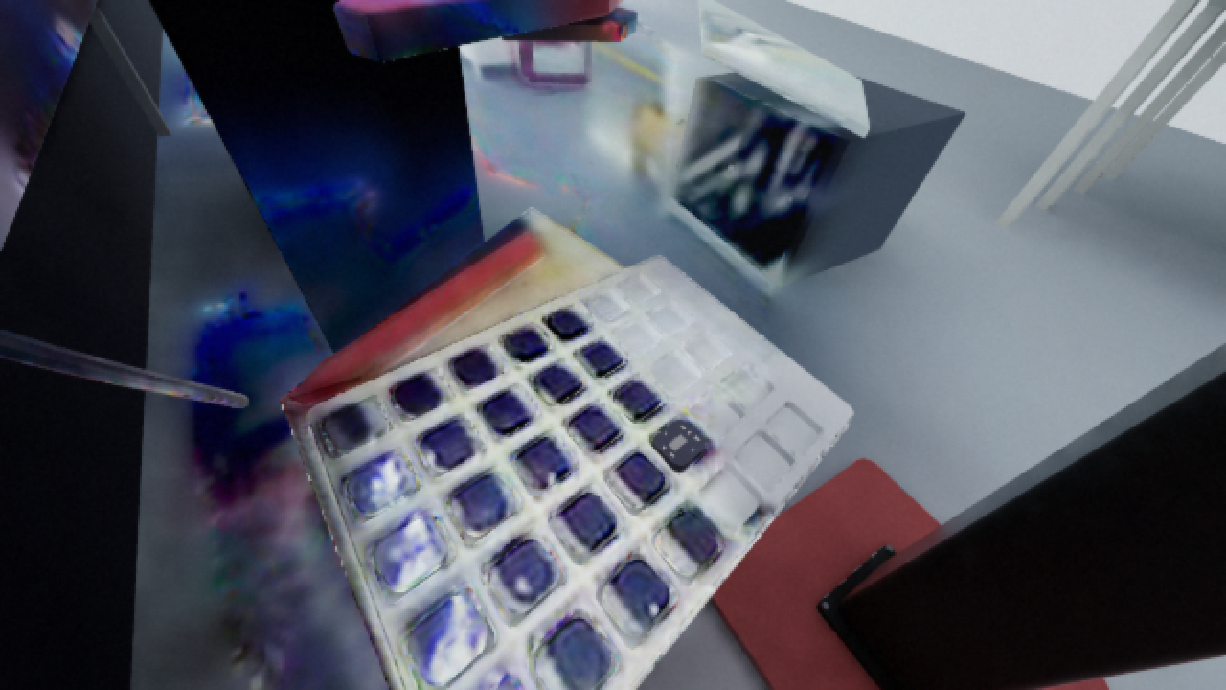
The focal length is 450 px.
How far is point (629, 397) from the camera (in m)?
0.463
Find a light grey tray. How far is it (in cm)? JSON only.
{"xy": [788, 426], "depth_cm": 48.4}
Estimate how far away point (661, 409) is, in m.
0.460
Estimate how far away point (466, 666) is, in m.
0.295
